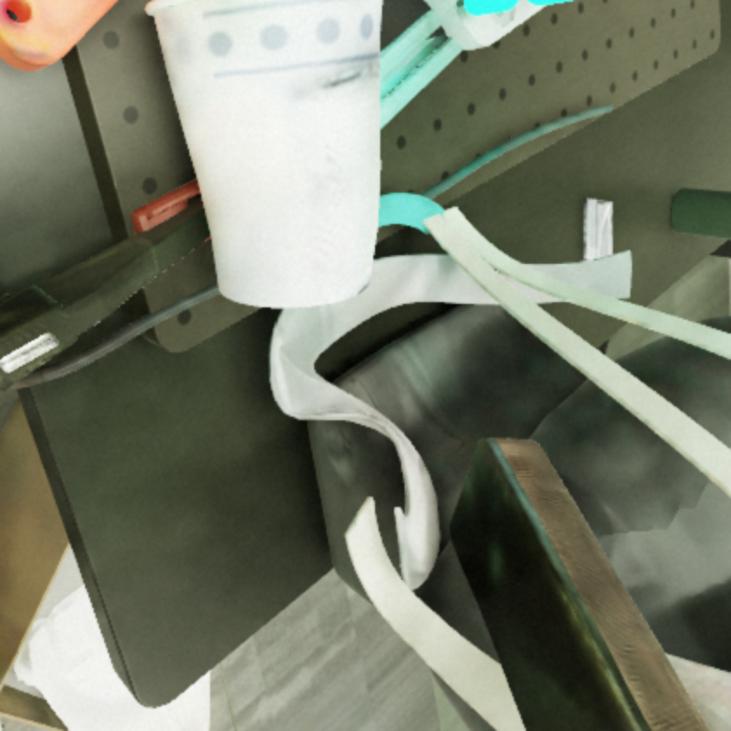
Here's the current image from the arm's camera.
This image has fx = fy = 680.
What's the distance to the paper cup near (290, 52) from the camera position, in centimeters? 16.7 cm.
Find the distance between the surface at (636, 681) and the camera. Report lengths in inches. 3.3 in.
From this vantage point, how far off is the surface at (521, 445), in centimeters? 10.2 cm.
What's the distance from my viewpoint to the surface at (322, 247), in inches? 7.8 in.
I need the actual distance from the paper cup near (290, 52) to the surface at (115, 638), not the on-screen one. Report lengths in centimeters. 23.2 cm.
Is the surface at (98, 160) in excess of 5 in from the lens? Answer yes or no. Yes.
